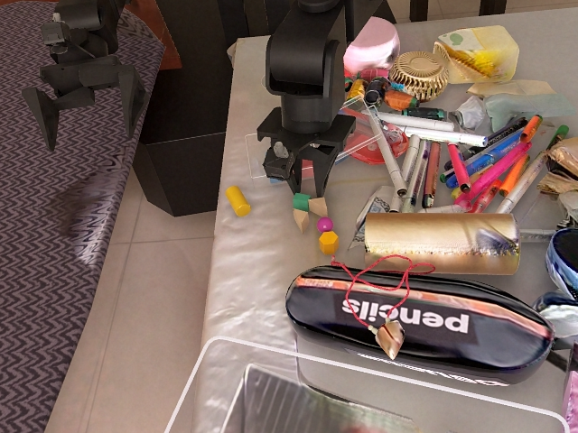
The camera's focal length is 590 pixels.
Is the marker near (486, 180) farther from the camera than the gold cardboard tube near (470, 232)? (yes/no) yes
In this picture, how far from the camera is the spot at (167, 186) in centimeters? around 119.0 cm
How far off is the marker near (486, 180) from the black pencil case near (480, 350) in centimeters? around 25.4 cm
